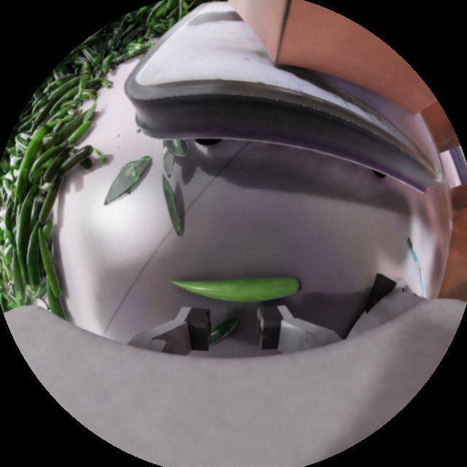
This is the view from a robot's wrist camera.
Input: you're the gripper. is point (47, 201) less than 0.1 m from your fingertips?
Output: Nope
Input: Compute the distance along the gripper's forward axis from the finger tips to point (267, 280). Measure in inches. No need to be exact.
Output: 2 in
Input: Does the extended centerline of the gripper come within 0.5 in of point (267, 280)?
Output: Nope
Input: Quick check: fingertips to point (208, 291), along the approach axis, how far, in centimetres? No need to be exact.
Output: 4 cm
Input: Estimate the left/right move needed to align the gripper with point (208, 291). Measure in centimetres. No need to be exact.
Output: Left 2 cm
